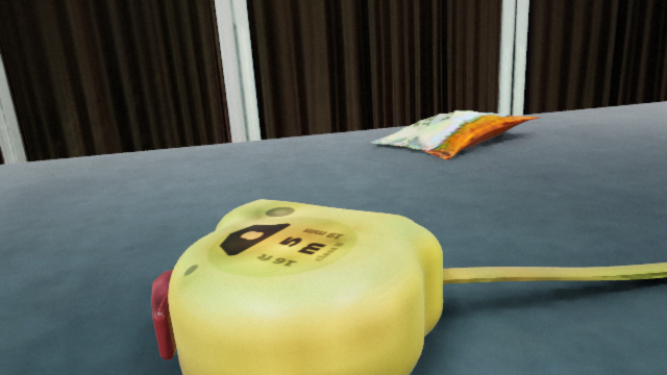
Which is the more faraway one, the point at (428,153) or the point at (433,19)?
The point at (433,19) is further.

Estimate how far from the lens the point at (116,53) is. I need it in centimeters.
Estimated at 81.2 centimeters.

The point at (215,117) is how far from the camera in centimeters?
Maybe 77.8 centimeters.

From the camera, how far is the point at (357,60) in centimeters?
The point at (357,60) sits about 81.7 centimeters away.

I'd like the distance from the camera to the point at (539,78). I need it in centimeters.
90.7 centimeters from the camera.

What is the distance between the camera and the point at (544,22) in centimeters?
Its depth is about 87.8 centimeters.

